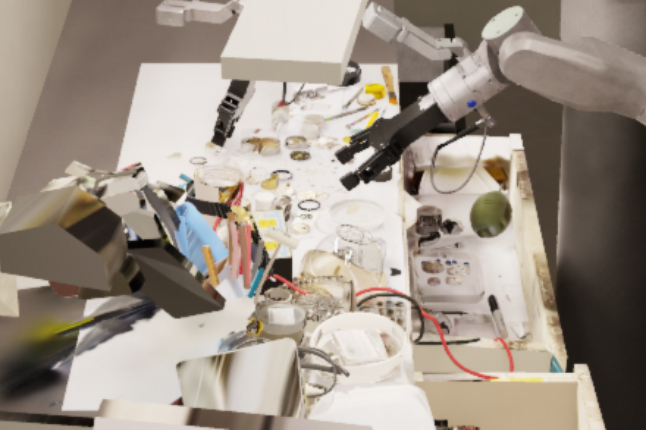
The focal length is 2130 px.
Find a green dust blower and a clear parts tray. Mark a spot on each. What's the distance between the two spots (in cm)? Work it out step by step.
Green dust blower: at (494, 215), depth ≈ 315.0 cm
Clear parts tray: at (460, 295), depth ≈ 297.9 cm
Gap across the image ≈ 11.6 cm
Depth gap = 315.0 − 297.9 = 17.1 cm
Straight-line distance = √(gap across the image² + depth gap²) = √(11.6² + 17.1²) = 20.7 cm
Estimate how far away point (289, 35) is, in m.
1.79
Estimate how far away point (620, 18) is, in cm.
286.8
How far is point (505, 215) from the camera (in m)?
3.16
